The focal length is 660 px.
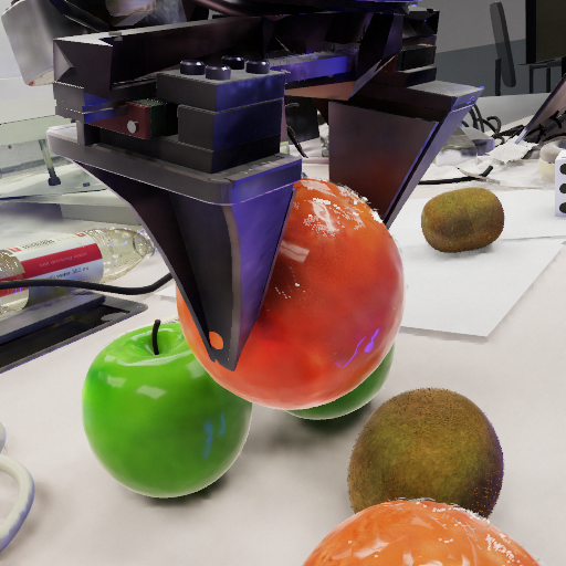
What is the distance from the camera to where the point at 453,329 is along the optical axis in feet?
1.435

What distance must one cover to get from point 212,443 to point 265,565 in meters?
0.054

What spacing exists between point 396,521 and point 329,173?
13.2 cm

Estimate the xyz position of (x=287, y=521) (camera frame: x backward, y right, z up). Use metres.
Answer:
(-0.285, 0.002, -0.102)

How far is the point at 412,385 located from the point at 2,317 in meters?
0.377

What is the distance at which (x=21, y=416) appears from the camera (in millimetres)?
409

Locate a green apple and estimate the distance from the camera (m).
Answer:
(143, 418), 0.272 m

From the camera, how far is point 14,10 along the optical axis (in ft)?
0.672

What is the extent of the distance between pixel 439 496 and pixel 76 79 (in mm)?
177

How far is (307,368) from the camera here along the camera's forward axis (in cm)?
19.4

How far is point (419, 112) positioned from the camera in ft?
0.739

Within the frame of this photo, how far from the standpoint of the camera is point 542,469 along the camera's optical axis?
296 mm

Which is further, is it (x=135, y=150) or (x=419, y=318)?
(x=419, y=318)

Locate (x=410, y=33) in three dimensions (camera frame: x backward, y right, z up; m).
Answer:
(-0.237, 0.046, 0.089)

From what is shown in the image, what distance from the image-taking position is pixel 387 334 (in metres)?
0.203

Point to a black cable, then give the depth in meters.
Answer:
(116,291), 0.568 meters

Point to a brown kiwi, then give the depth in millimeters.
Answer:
(459,212), 567 millimeters

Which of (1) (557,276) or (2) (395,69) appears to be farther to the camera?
(1) (557,276)

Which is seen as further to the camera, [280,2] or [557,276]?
[557,276]

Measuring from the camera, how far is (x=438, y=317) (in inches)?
18.12
